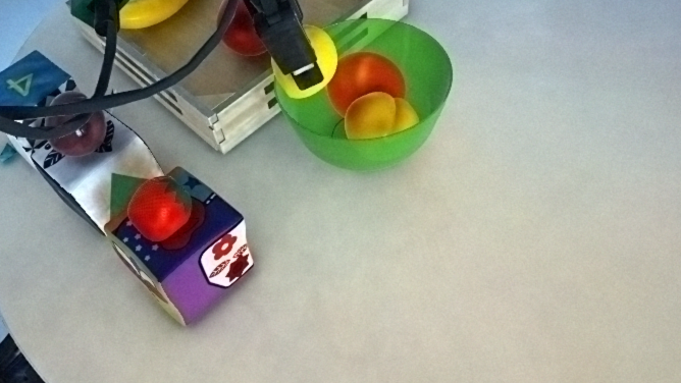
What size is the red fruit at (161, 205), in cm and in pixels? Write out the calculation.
True span ~ 4.5 cm
Opposite edges: (137, 230), (181, 186)
Span in pixels = sqrt((181 - 137)**2 + (230 - 186)**2) = 62 px
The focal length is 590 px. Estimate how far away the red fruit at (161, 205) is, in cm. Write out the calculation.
Distance = focal length * true span / span in pixels = 590 * 4.5 / 62 = 42.8 cm
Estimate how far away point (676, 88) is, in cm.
55.4
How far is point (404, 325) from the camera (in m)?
0.449
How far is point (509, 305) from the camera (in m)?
0.447
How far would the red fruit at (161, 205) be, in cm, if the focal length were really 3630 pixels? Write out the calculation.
Distance = focal length * true span / span in pixels = 3630 * 4.5 / 62 = 263.5 cm
